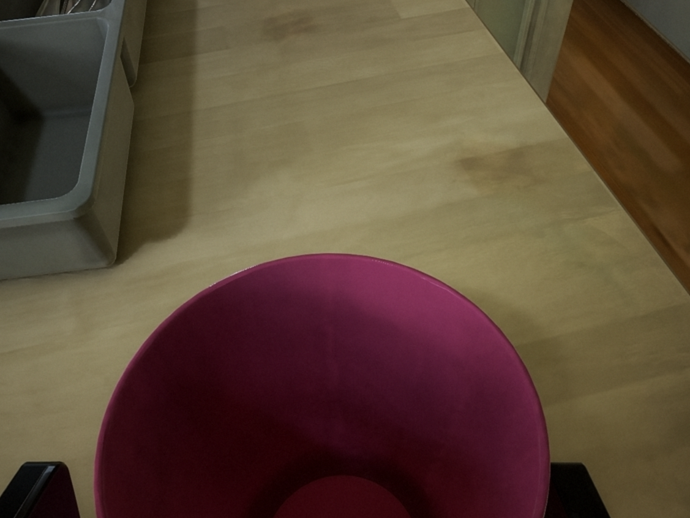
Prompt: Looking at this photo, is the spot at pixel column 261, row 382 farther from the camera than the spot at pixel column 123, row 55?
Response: no

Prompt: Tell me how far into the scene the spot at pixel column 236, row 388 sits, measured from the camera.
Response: 14.8 centimetres

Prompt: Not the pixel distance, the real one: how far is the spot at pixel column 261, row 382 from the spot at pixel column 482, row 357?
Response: 5.6 centimetres

